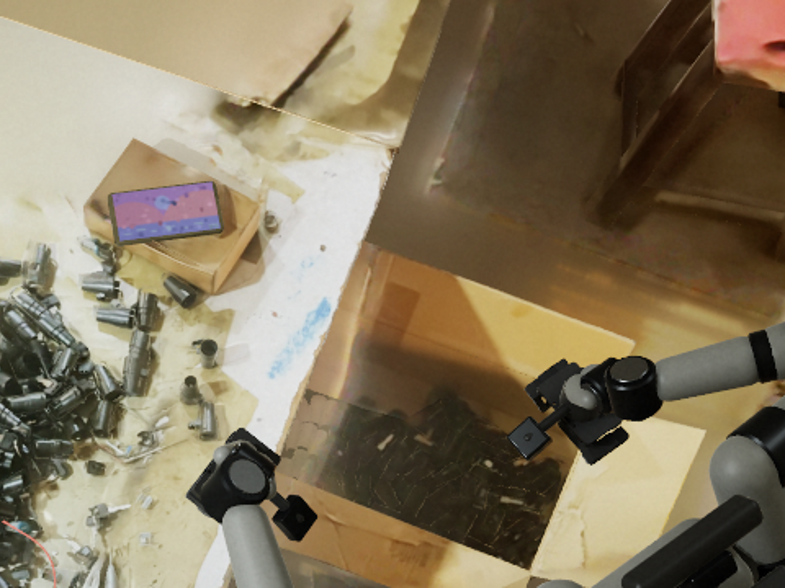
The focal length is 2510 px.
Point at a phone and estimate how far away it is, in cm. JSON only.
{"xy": [177, 213], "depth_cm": 323.9}
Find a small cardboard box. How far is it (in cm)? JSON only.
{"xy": [210, 262], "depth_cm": 322.6}
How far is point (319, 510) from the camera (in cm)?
342.6
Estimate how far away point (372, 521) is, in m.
3.429
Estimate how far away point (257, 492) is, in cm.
283.1
